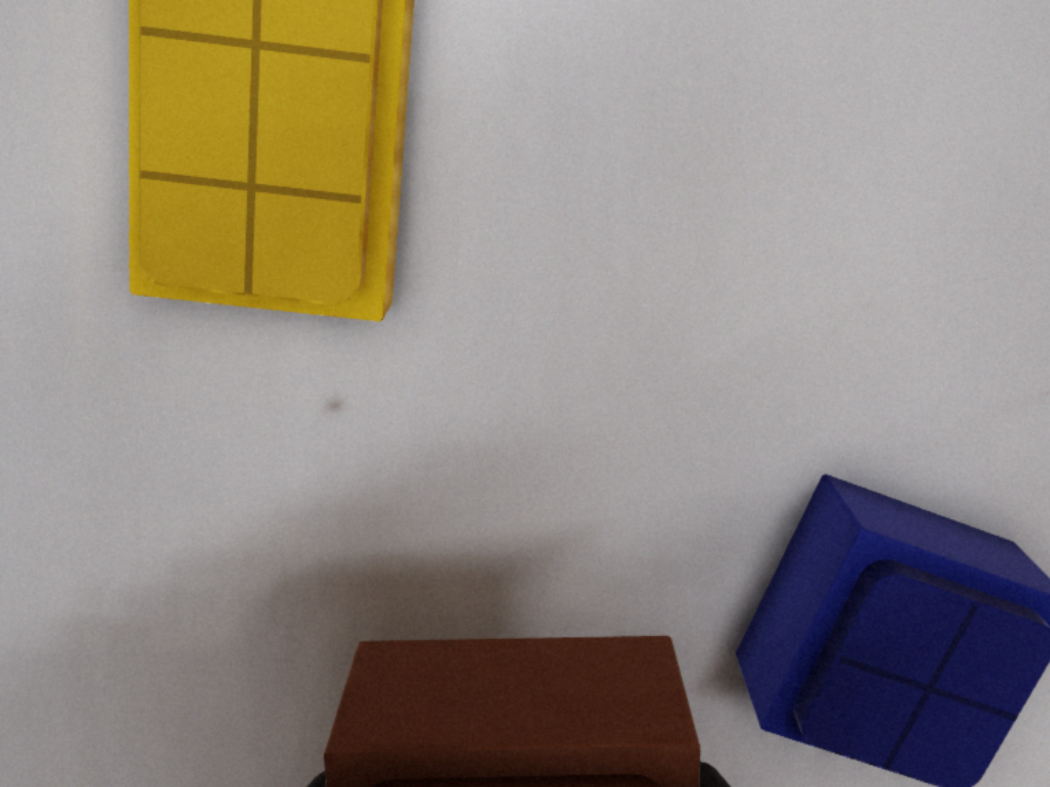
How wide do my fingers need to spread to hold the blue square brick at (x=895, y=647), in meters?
approx. 0.037 m
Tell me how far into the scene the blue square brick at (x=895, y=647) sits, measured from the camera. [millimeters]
approx. 137 mm
